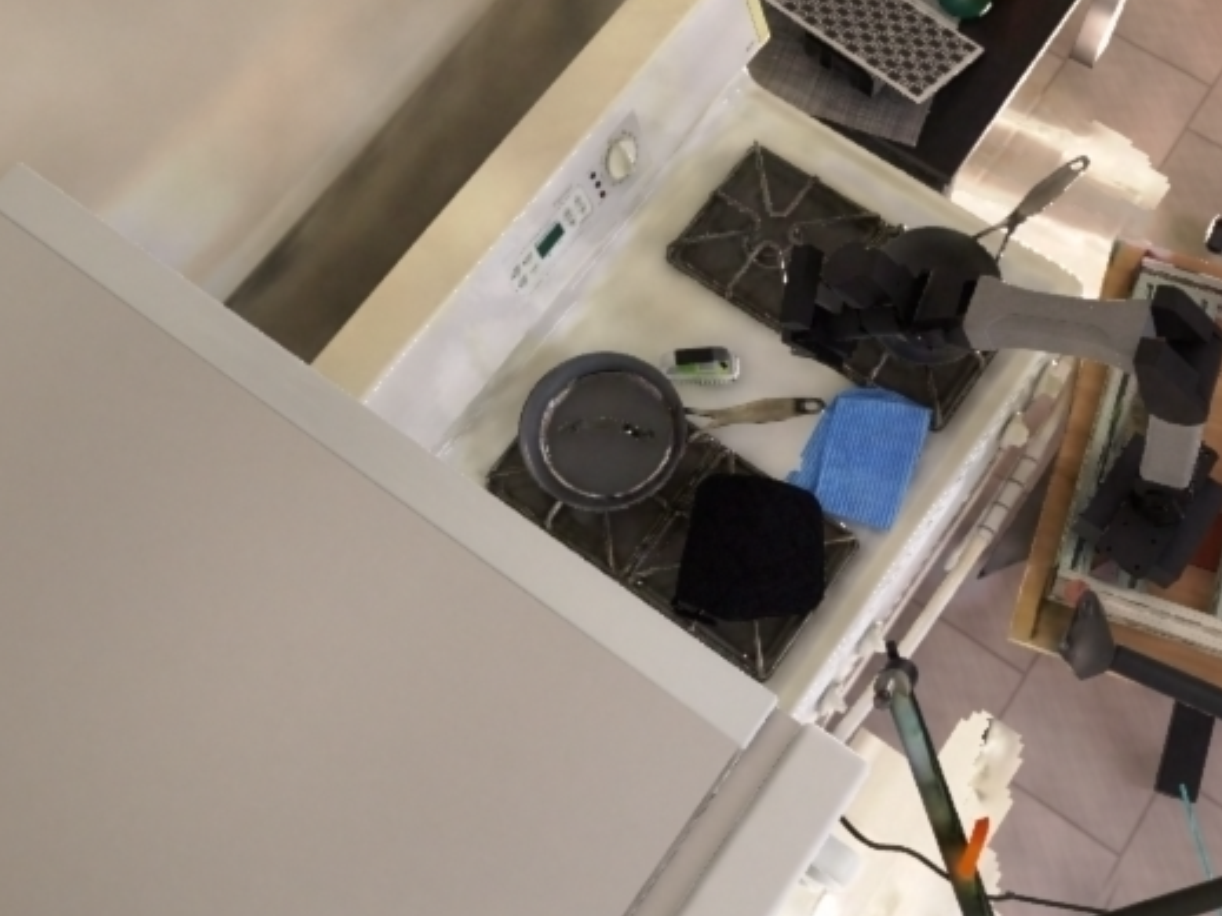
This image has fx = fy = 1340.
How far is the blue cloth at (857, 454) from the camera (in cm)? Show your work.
Real size: about 17.9 cm
Opposite edges: (835, 513), (882, 389)
Size in pixels = sqrt((882 - 835)^2 + (513 - 389)^2) = 133 px
Depth = focal length * real size / size in pixels = 1340 * 17.9 / 133 = 180.3 cm
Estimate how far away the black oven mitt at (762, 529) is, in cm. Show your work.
Real size: about 18.0 cm
Opposite edges: (741, 621), (774, 478)
Size in pixels = sqrt((774 - 741)^2 + (621 - 478)^2) = 147 px
Depth = focal length * real size / size in pixels = 1340 * 18.0 / 147 = 164.1 cm
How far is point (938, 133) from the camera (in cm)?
205.8
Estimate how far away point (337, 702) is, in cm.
83.5
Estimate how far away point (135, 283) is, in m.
0.937
